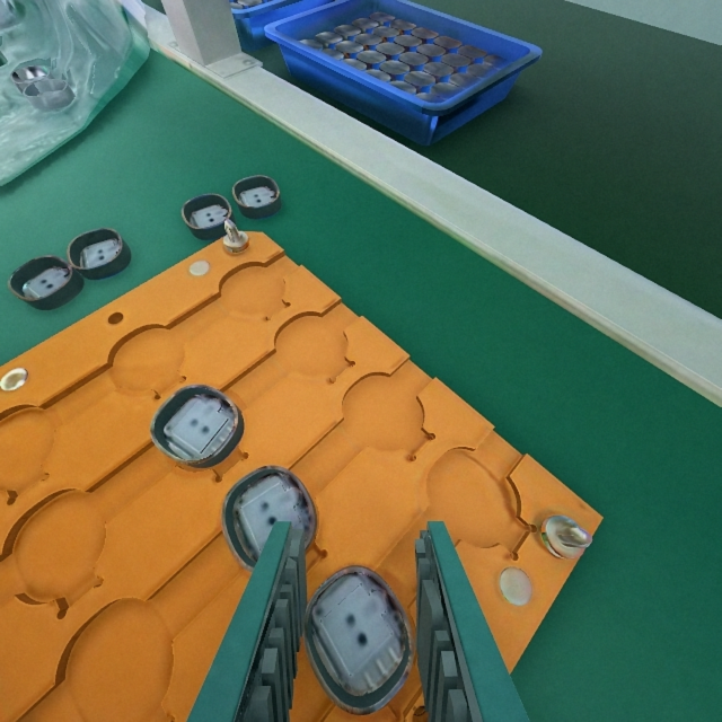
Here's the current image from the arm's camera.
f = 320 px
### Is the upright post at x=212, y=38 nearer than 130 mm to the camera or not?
No

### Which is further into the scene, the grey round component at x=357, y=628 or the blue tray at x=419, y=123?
The blue tray

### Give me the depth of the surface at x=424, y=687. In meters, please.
0.062 m

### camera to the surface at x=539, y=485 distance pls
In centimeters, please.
10.4 cm

